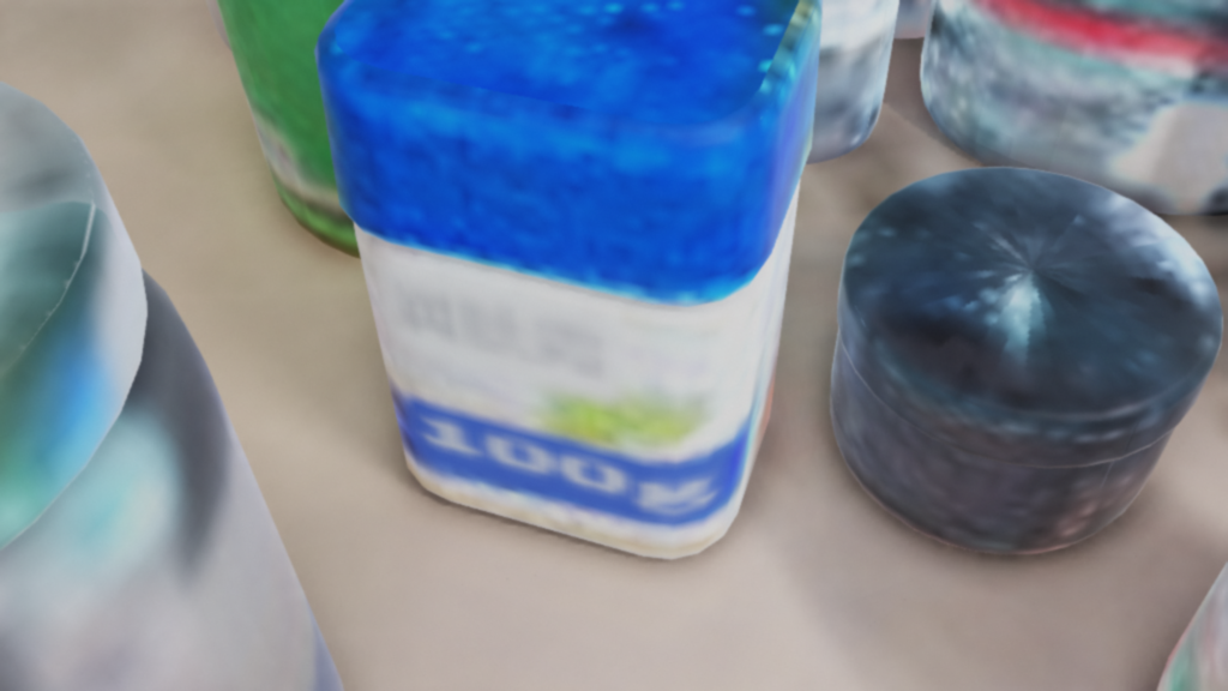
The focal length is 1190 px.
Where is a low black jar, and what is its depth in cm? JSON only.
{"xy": [993, 316], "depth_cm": 17.8}
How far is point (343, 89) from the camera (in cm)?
14.6
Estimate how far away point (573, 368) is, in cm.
16.8
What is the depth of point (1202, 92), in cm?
22.8
